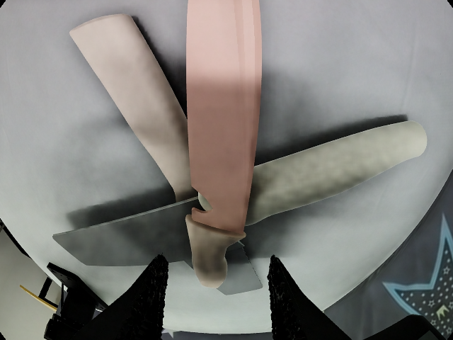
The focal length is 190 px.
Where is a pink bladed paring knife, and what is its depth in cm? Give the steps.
Position in the image: (214, 160)
Endpoints: (188, 143), (256, 144)
Size in pixels = √((256 - 188)² + (144 - 143)²) = 68 px
Real size ≈ 2.0 cm
Depth = focal length · real size / size in pixels = 190 · 2.0 / 68 = 5.6 cm
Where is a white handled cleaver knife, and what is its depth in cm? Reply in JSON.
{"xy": [326, 175], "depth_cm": 6.9}
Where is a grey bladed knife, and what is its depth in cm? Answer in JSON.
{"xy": [136, 75], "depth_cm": 5.9}
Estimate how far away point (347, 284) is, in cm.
20.5
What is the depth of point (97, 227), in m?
0.091
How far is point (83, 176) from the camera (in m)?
0.098
